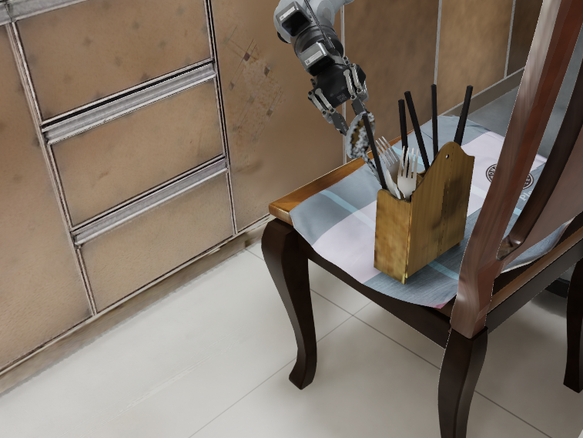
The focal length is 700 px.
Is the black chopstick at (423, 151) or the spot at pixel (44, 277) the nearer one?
the black chopstick at (423, 151)
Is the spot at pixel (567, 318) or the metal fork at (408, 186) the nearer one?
the metal fork at (408, 186)
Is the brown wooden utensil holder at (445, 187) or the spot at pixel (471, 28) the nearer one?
the brown wooden utensil holder at (445, 187)
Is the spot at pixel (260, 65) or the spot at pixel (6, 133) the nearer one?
the spot at pixel (6, 133)
